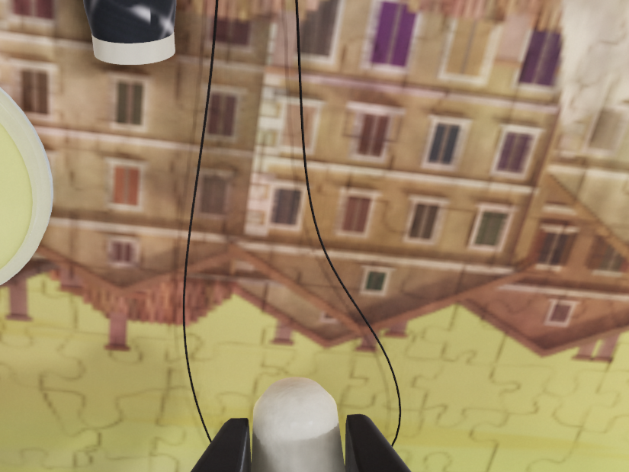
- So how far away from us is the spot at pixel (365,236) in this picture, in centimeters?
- About 14.0 centimeters.
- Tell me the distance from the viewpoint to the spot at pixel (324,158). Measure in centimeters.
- About 13.1 centimeters.
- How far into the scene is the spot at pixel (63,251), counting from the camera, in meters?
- About 0.137 meters.
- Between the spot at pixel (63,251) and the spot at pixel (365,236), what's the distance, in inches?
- About 2.1 inches.
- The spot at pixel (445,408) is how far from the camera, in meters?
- About 0.163 meters.
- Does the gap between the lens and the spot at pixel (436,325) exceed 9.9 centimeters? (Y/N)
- Y.
